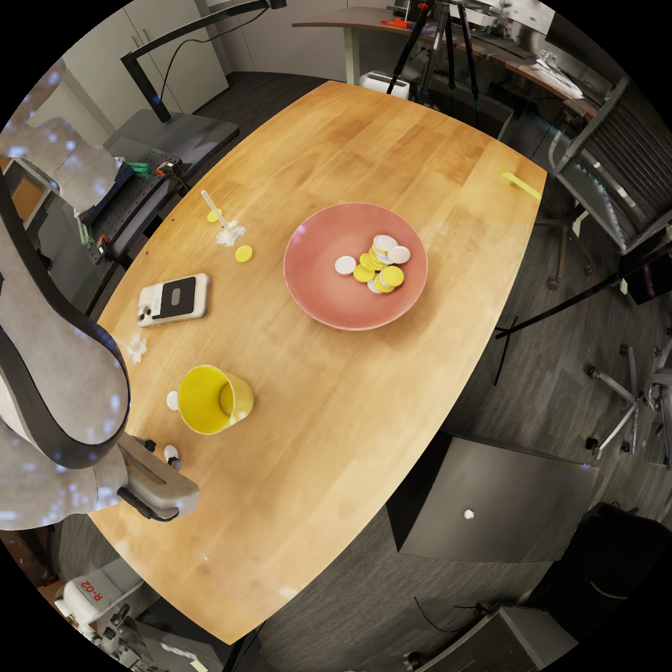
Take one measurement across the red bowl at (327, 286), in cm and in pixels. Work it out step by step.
True size ~ 17.3 cm
Edge pixels: (283, 266), (427, 266)
Size in the image = 427 - 283 = 144 px
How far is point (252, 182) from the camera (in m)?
0.421
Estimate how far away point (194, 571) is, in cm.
28.6
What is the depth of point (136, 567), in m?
0.284
